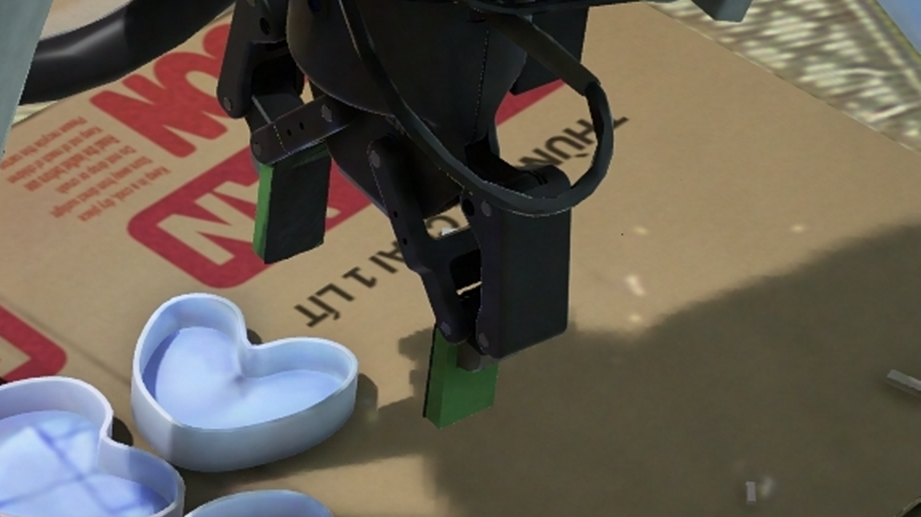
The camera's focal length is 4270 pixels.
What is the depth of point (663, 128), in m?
1.659
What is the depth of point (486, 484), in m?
1.489
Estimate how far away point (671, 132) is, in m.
1.658
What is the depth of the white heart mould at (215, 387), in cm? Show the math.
True size ≈ 7.5 cm
Edge pixels: (134, 355), (333, 434)
Apparent size = √((333 − 134)² + (434 − 355)²) = 214 px
Distance from the camera = focal length × true size / apparent size = 4270 × 7.5 / 214 = 149.6 cm
